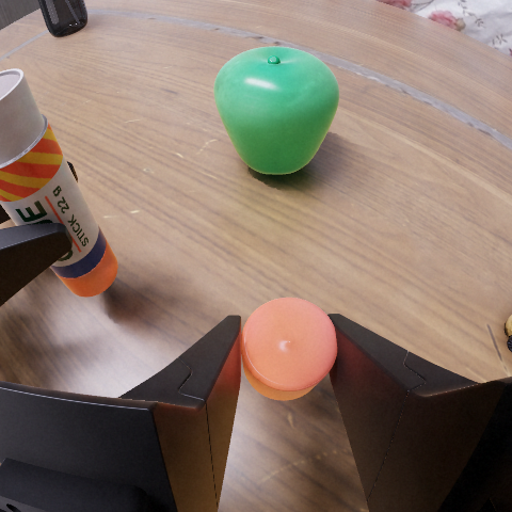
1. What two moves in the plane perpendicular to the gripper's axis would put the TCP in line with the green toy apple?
0.002 m left and 0.078 m up
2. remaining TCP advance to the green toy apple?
0.075 m
